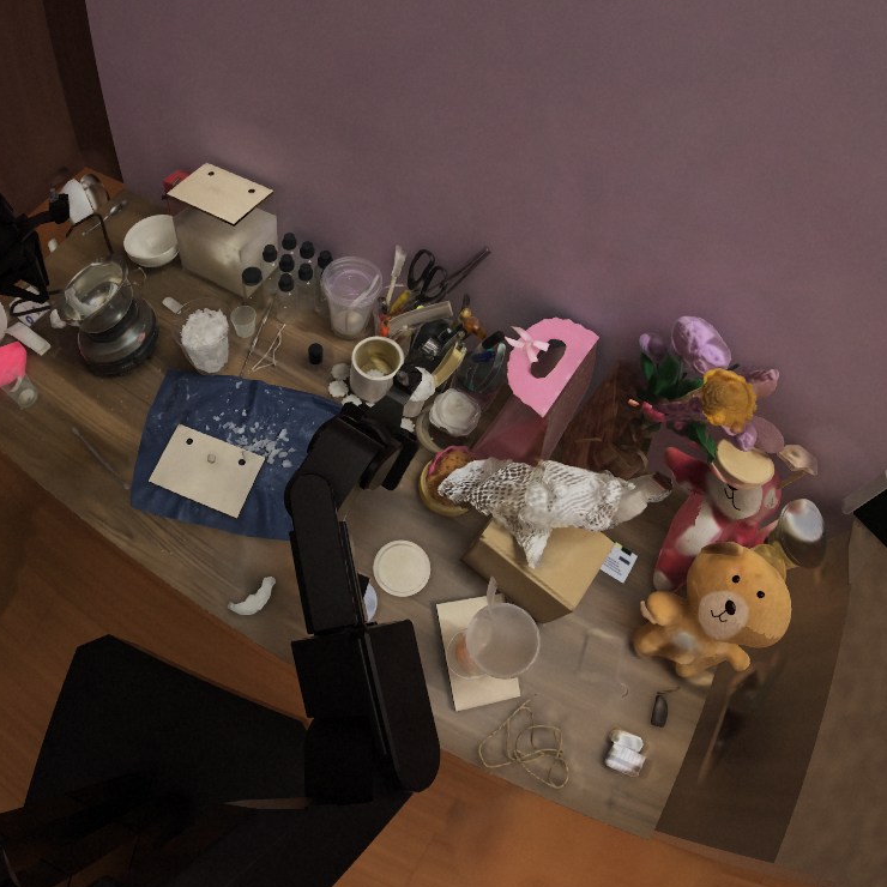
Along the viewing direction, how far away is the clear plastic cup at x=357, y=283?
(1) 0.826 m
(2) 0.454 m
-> (1) 0.826 m
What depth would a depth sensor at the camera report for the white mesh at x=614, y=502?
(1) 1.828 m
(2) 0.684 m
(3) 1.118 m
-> (2) 0.684 m
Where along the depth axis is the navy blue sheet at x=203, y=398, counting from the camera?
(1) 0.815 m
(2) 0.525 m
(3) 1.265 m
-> (1) 0.815 m
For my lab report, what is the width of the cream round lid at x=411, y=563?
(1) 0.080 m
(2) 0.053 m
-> (1) 0.080 m
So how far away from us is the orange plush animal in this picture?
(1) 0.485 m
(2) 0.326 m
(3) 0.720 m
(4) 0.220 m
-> (3) 0.720 m
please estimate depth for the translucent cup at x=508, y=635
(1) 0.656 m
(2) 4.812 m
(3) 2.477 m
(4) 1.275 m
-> (1) 0.656 m
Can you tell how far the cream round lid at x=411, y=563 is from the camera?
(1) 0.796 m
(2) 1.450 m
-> (1) 0.796 m
